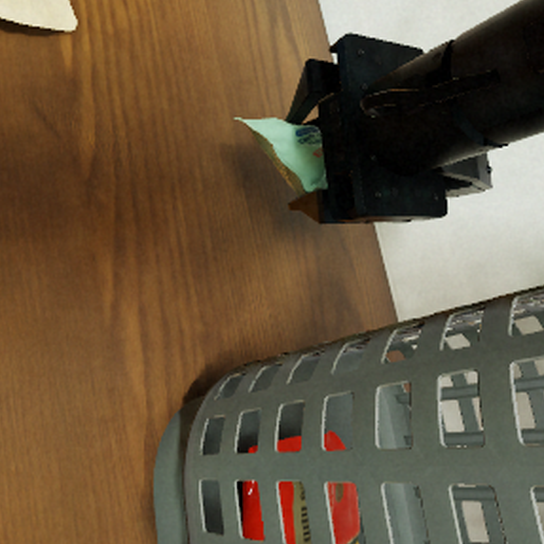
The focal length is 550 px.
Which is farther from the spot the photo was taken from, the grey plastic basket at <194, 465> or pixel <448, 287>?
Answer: pixel <448, 287>
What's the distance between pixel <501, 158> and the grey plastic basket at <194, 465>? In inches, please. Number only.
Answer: 15.6
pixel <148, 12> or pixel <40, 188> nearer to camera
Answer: pixel <40, 188>
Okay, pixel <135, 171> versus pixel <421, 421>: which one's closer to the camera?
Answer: pixel <421, 421>
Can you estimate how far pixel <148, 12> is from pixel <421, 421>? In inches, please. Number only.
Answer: 12.1
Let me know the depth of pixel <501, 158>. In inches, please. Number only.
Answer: 19.7
